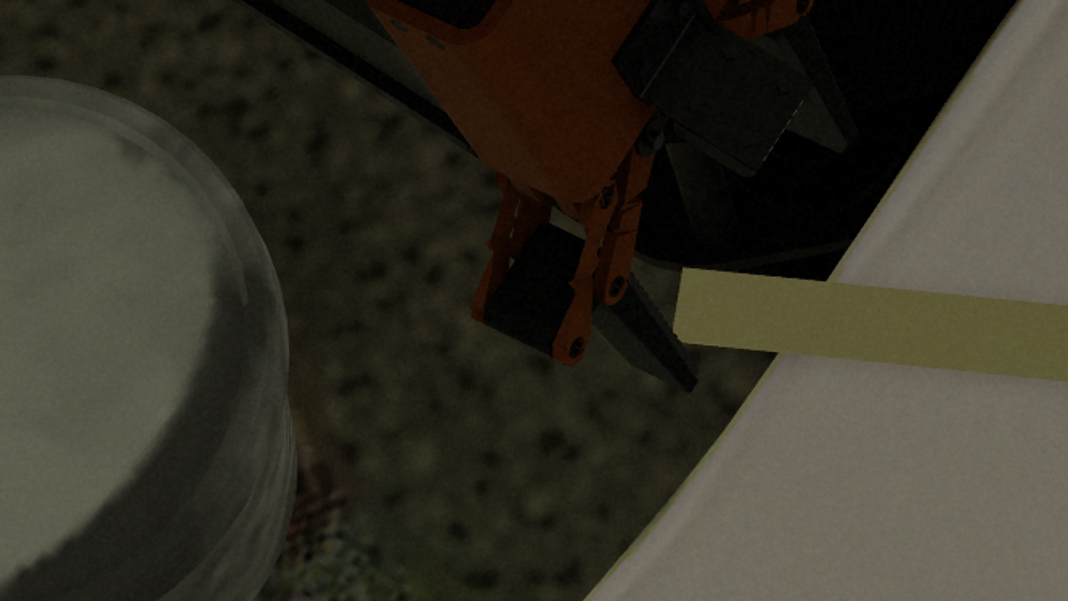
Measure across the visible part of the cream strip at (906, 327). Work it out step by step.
Real size ~ 2.5 cm
Opposite edges: (903, 364), (910, 289)
Apparent size = sqrt((910 - 903)**2 + (364 - 289)**2) = 75 px
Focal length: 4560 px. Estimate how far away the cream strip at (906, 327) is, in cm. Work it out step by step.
Depth = focal length * real size / apparent size = 4560 * 2.5 / 75 = 152.0 cm
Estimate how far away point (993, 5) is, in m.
1.834
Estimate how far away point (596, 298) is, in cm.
116.7
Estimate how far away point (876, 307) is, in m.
1.437
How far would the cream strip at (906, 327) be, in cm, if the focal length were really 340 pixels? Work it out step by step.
Depth = focal length * real size / apparent size = 340 * 2.5 / 75 = 11.3 cm
